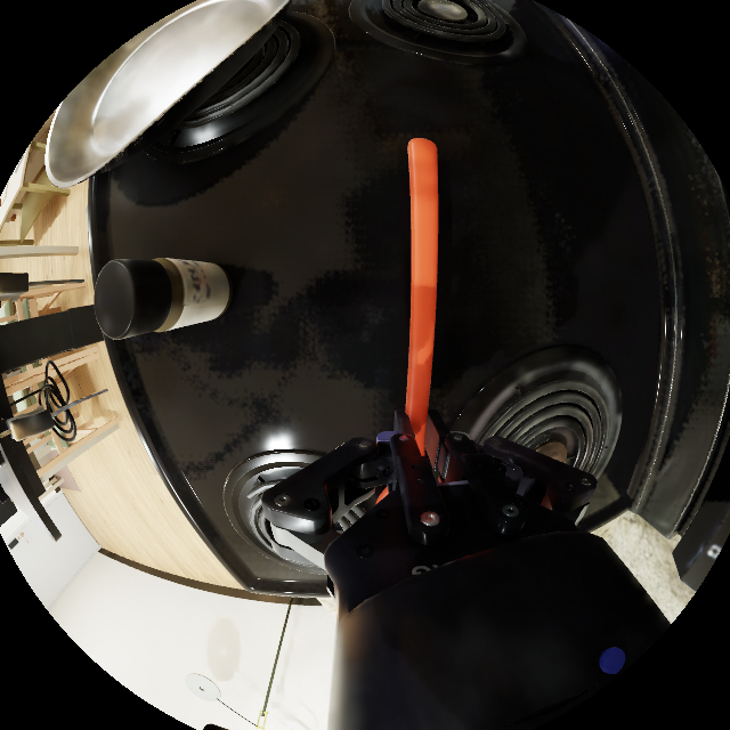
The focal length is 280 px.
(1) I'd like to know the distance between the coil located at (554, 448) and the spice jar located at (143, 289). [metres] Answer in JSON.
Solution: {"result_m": 0.301}
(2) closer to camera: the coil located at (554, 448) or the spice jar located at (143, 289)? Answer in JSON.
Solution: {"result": "spice jar"}
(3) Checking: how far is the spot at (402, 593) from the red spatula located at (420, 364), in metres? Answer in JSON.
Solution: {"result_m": 0.122}
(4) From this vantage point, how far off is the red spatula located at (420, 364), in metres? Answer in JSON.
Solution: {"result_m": 0.149}
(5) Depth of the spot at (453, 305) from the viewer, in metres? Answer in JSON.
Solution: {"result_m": 0.176}
